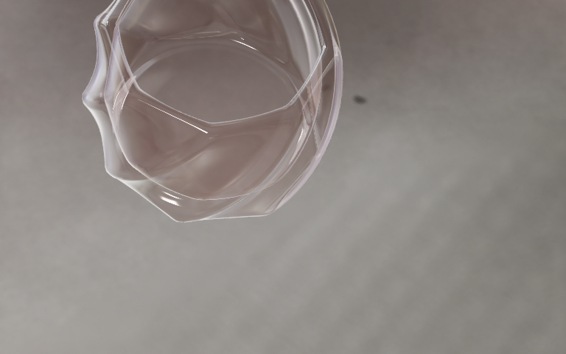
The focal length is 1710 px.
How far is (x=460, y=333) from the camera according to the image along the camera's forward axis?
1.517 feet

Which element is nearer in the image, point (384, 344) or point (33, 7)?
point (384, 344)

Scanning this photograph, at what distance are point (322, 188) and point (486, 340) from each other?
6.3 cm

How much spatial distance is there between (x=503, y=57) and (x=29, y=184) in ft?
0.479

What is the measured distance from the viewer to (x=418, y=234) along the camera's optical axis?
47.6 centimetres

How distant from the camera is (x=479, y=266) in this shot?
47.3 cm

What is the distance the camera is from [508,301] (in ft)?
1.537

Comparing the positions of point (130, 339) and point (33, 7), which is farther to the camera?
point (33, 7)

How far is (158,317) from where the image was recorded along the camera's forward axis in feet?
1.496

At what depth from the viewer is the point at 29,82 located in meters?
0.488

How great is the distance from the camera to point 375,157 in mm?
487

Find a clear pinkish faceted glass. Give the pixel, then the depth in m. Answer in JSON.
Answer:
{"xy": [264, 110], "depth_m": 0.484}

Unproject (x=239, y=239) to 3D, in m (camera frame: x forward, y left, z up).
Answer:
(0.470, 0.012, -0.017)

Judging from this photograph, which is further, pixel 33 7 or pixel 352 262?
pixel 33 7

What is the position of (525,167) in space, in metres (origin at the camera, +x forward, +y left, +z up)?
(0.490, -0.070, 0.003)

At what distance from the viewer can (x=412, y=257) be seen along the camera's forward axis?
0.472 metres

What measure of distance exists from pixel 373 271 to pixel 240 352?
0.146 feet

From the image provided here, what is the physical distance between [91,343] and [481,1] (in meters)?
0.163
